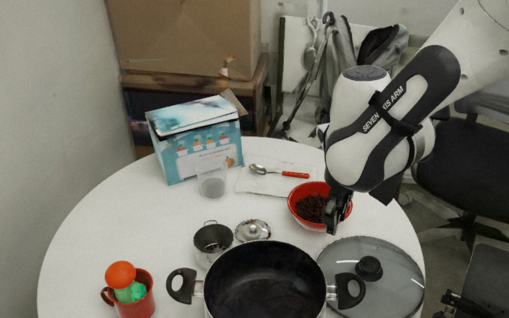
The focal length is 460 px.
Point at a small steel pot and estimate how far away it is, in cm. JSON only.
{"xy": [200, 244], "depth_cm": 110.4}
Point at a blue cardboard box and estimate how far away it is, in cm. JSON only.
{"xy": [215, 134], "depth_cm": 127.1}
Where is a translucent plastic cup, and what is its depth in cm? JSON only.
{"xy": [207, 169], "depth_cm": 128.1}
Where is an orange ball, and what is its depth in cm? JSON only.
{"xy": [113, 276], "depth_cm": 91.7}
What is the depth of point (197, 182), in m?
1.320
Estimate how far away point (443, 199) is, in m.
1.714
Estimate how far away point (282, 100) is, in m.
1.993
